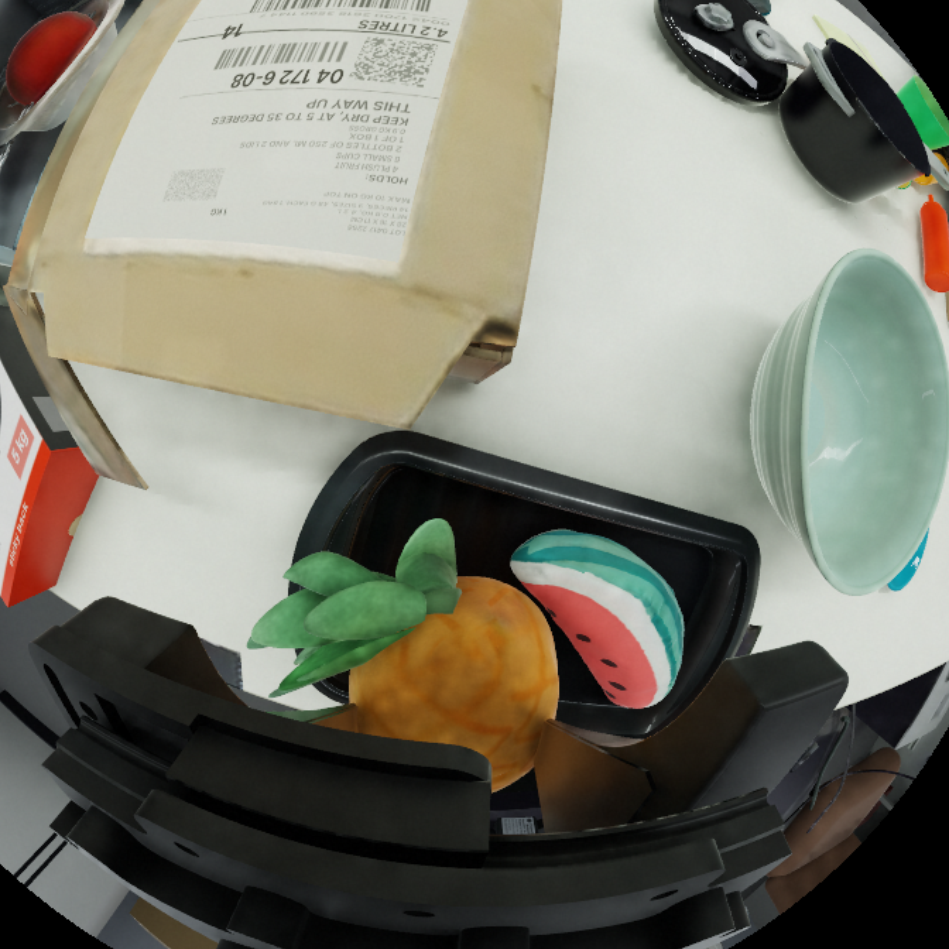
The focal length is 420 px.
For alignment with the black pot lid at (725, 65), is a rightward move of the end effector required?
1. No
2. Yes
2. Yes
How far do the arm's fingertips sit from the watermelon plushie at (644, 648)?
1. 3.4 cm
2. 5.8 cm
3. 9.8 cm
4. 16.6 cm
3. 9.8 cm
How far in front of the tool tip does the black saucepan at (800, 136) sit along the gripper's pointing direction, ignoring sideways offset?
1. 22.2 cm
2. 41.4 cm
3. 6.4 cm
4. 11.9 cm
4. 11.9 cm
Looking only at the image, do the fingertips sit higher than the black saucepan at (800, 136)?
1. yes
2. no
2. no
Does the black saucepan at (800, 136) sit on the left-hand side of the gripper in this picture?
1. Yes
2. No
2. No
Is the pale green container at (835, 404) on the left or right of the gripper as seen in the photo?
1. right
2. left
1. right
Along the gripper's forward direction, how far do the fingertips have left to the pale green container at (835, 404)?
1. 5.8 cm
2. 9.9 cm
2. 9.9 cm
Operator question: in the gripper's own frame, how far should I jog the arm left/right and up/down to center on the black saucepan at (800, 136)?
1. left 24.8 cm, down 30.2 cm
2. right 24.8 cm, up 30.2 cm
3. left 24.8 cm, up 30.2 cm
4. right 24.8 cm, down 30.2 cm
2. right 24.8 cm, up 30.2 cm
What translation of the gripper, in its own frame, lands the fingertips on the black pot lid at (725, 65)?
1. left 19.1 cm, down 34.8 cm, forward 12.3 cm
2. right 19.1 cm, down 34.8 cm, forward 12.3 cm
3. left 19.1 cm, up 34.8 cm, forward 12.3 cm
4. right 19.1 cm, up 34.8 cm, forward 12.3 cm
4. right 19.1 cm, up 34.8 cm, forward 12.3 cm
